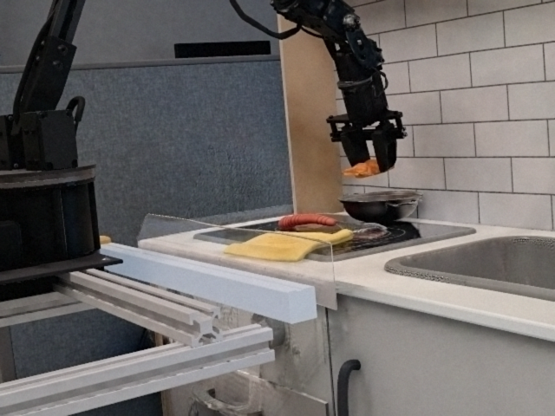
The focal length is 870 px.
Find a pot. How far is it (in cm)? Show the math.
Position in the image: (360, 203)
Edges: (344, 208), (417, 204)
Apparent size = √((417 − 344)² + (208 − 204)²) = 73 px
Real size ≈ 8.3 cm
Depth = focal length × real size / apparent size = 870 × 8.3 / 73 = 98.9 cm
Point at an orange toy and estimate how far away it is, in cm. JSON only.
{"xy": [370, 169], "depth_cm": 98.4}
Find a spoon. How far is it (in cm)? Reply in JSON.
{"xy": [303, 220], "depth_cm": 98.0}
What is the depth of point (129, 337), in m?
1.191
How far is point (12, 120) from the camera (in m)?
0.729
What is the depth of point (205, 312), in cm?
50.7
